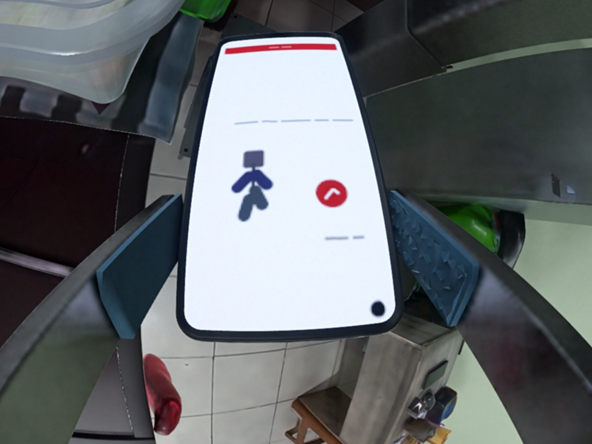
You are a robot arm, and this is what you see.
the striped cloth located at [182, 69] depth value = 6.9 in
d(pixel [292, 98], the smartphone located at [284, 250]) = 2.7 in
Distance (pixel [396, 298], the striped cloth located at [182, 69]) = 8.4 in
pixel [201, 169] range from camera = 3.7 in
pixel [229, 69]–pixel [352, 266] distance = 4.3 in
nearer item, pixel [367, 139] vs pixel [396, 298] = Pixel [396, 298]
